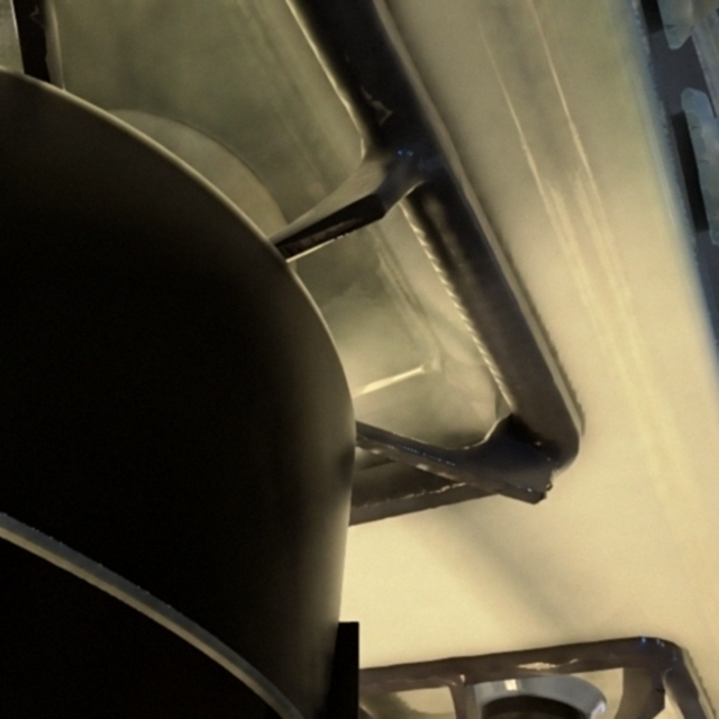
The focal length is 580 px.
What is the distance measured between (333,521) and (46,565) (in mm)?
154

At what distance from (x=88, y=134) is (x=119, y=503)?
65 mm

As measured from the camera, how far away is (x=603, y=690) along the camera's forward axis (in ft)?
1.31

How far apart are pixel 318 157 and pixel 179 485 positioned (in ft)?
0.47

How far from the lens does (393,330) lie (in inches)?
9.05

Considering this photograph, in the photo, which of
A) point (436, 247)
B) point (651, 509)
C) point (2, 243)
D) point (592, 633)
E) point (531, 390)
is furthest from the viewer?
point (592, 633)

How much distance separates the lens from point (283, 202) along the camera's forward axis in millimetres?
201

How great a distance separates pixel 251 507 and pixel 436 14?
0.12 meters

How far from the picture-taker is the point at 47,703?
0.18 metres

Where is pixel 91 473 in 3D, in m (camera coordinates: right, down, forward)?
(-0.029, 0.012, 0.063)

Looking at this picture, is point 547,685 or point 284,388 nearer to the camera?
point 284,388

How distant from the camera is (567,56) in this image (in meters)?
0.13

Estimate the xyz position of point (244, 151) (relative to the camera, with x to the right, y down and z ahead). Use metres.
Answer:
(-0.038, -0.068, 0.192)

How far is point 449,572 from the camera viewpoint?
11.02 inches

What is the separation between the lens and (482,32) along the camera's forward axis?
0.446 ft

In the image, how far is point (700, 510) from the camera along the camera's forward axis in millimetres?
220

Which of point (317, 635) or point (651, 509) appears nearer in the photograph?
point (317, 635)

